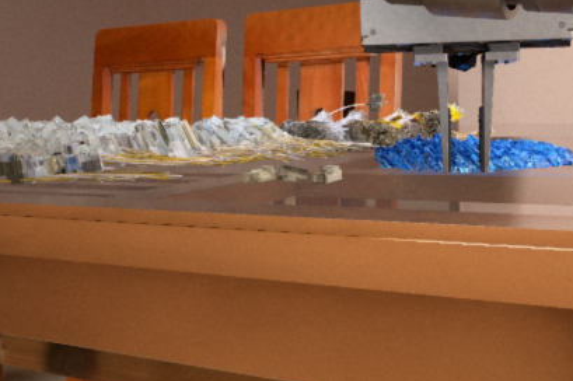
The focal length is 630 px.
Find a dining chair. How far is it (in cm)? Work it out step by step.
Position in the image: (164, 56)
Opposite edges: (156, 112), (161, 22)
Apparent size = √((161 − 156)² + (112 − 22)²) = 90 px
Physical size ≈ 22.4 cm
Distance = focal length × physical size ÷ apparent size = 630 × 22.4 ÷ 90 = 156.8 cm
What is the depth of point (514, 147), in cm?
56.8
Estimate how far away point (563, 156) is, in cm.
56.9
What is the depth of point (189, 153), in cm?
68.1
